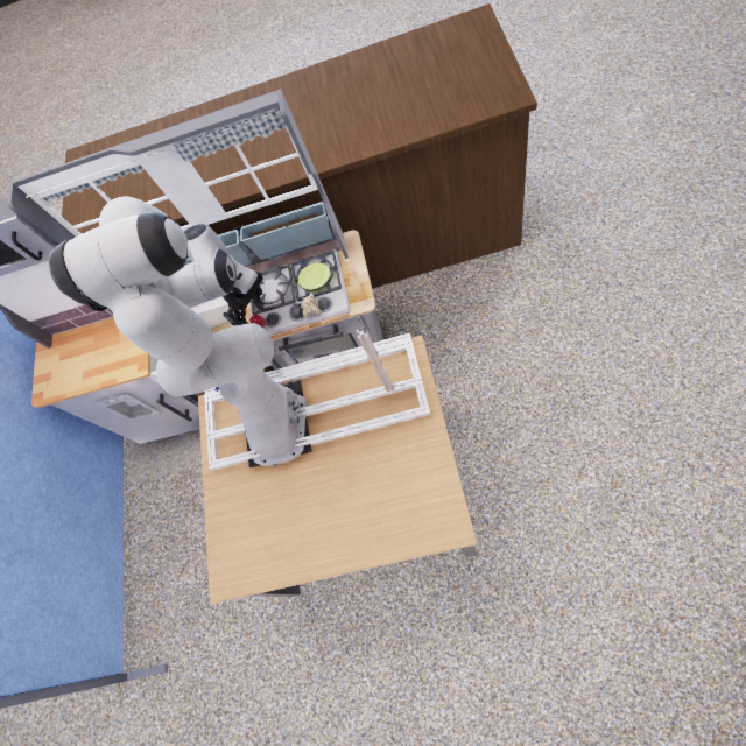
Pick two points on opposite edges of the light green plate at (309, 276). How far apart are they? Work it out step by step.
Physical span ≈ 9.2 cm
Opposite edges: (298, 276), (328, 276)
Span in the image = 328 - 298 = 30 px
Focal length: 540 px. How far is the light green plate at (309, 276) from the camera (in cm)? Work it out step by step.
Depth = focal length · physical span / span in the image = 540 · 9.2 / 30 = 165.6 cm
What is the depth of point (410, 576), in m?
1.729
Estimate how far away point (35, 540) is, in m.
1.567
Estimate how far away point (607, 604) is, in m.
1.584
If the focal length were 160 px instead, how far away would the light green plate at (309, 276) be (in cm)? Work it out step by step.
Depth = focal length · physical span / span in the image = 160 · 9.2 / 30 = 49.1 cm
